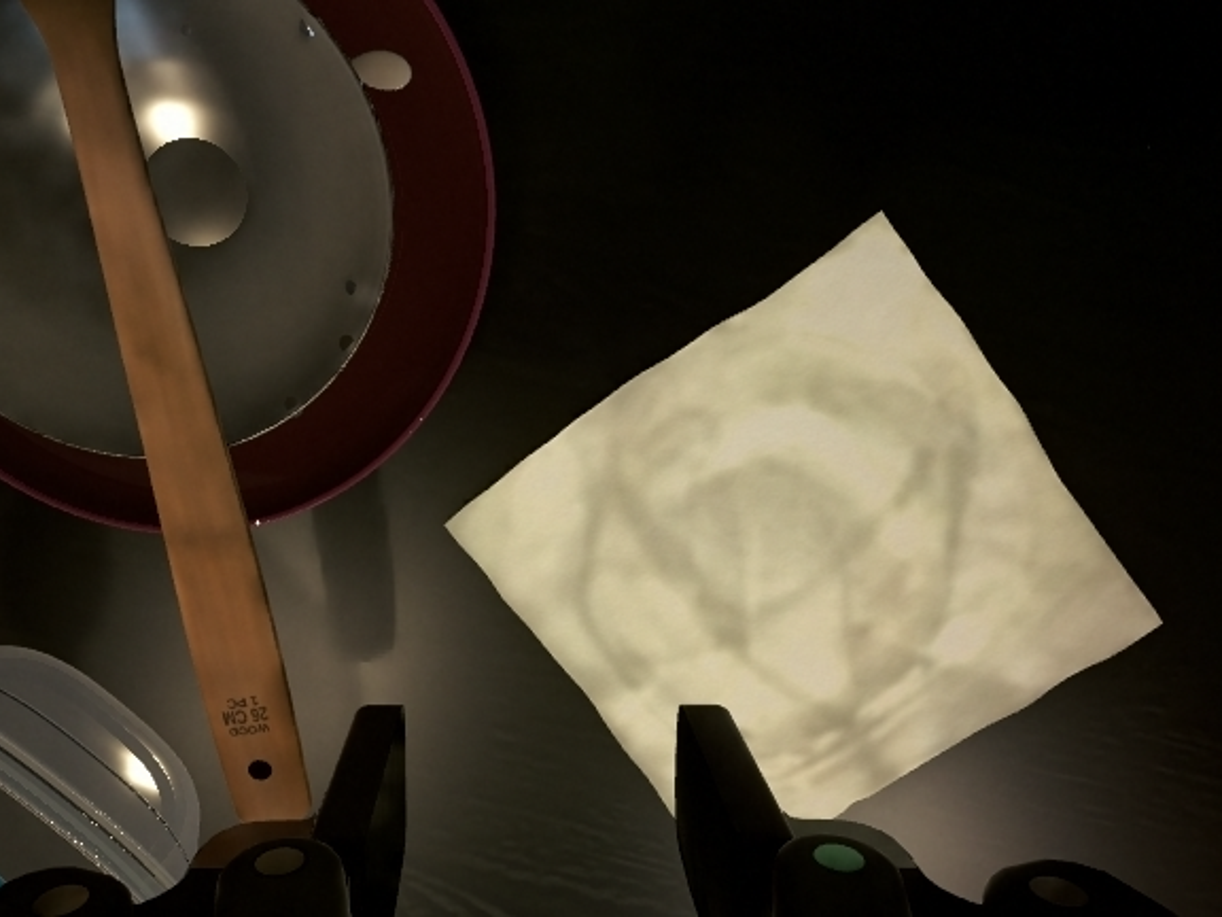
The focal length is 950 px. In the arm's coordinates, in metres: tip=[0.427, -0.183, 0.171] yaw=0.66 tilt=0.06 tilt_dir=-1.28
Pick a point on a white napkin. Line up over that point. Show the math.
White napkin: pixel (868, 614)
Spot straight below the gripper: (539, 492)
Offset right in the image ≈ 0.106 m
Offset up in the image ≈ -0.040 m
Image right, in the arm's axes = (cos(yaw), sin(yaw)) = (cos(0.66), sin(0.66)) = (0.790, 0.613)
Image up, in the arm's axes = (-sin(yaw), cos(yaw)) = (-0.613, 0.790)
Move = offset right × image right + offset up × image up = 0.106 × (0.790, 0.613) + (-0.040) × (-0.613, 0.790) = (0.108, 0.033) m
Goal = tip + move = (0.427, -0.183) + (0.108, 0.033) = (0.535, -0.150) m
Distance to move = √(0.108² + 0.033²) = 0.113 m
Lined up to begin with (within 0.02 m)? 0.113 ≥ 0.02, so no
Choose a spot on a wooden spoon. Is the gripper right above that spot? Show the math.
Wooden spoon: pixel (194, 540)
Spot straight below the gripper: (539, 492)
Offset right in the image ≈ -0.086 m
Offset up in the image ≈ 0.003 m
Image right, in the arm's axes = (cos(yaw), sin(yaw)) = (cos(0.66), sin(0.66)) = (0.790, 0.613)
Image up, in the arm's axes = (-sin(yaw), cos(yaw)) = (-0.613, 0.790)
Move = offset right × image right + offset up × image up = -0.086 × (0.790, 0.613) + 0.003 × (-0.613, 0.790) = (-0.070, -0.050) m
Goal = tip + move = (0.427, -0.183) + (-0.070, -0.050) = (0.357, -0.233) m
Distance to move = √((-0.070)² + (-0.050)²) = 0.086 m
Lined up (within 0.02 m)? 0.086 ≥ 0.02, so no
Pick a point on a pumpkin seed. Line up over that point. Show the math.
Pumpkin seed: pixel (372, 73)
Spot straight below the gripper: (539, 492)
Offset right in the image ≈ -0.047 m
Offset up in the image ≈ 0.122 m
Image right, in the arm's axes = (cos(yaw), sin(yaw)) = (cos(0.66), sin(0.66)) = (0.790, 0.613)
Image up, in the arm's axes = (-sin(yaw), cos(yaw)) = (-0.613, 0.790)
Move = offset right × image right + offset up × image up = -0.047 × (0.790, 0.613) + 0.122 × (-0.613, 0.790) = (-0.112, 0.068) m
Goal = tip + move = (0.427, -0.183) + (-0.112, 0.068) = (0.315, -0.115) m
Distance to move = √((-0.112)² + 0.068²) = 0.131 m
Lined up to begin with (within 0.02 m)? 0.131 ≥ 0.02, so no
